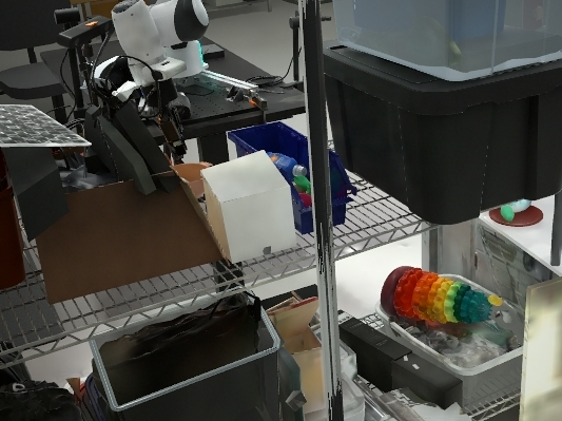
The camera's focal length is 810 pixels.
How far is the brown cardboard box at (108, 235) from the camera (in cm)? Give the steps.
True size ≈ 30.1 cm
Endpoints: (38, 250), (205, 215)
Size in the image = √((205 - 38)² + (250 - 215)²) = 171 px
Distance = focal length × true size / size in the image = 810 × 30.1 / 171 = 142.6 cm
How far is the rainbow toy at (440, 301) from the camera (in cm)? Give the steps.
True size ≈ 11.3 cm
Endpoints: (438, 320), (444, 278)
Size in the image = √((444 - 438)² + (320 - 278)²) = 42 px
Distance = focal length × true size / size in the image = 810 × 11.3 / 42 = 217.9 cm
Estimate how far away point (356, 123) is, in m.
1.83
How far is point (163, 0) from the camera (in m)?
2.30
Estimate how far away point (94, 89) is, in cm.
172.1
